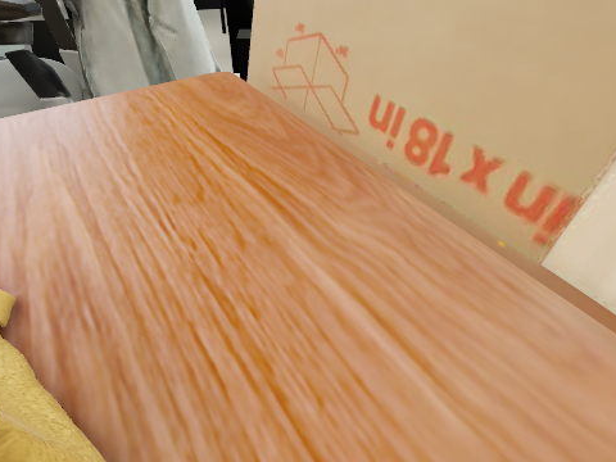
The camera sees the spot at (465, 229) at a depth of 24.8 centimetres.
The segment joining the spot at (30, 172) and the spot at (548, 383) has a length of 34.0 centimetres.
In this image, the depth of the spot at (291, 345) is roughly 16.4 centimetres.
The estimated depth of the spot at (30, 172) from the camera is 26.2 centimetres.
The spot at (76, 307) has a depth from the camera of 17.6 centimetres.
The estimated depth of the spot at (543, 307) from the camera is 18.3 centimetres.
